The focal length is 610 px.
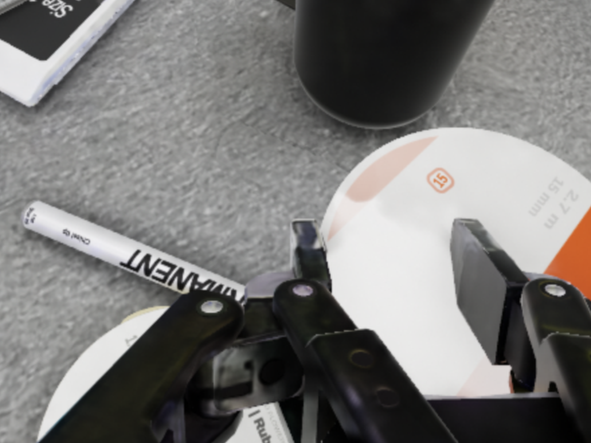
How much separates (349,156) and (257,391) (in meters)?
0.18

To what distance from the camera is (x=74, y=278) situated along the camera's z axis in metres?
0.26

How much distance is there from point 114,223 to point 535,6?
0.844 feet

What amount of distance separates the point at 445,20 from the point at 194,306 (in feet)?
0.49

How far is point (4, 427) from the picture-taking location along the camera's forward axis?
240 millimetres

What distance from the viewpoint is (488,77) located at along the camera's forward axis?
316 mm

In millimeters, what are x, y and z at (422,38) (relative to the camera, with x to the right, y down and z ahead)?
(47, -69, 222)

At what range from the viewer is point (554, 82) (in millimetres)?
318

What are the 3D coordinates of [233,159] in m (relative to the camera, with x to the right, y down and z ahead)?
(-0.030, -0.031, 0.288)

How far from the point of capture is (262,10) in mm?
323

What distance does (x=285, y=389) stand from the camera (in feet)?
0.41

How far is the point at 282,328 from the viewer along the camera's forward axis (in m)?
0.12

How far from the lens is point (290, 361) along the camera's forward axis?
12.5cm
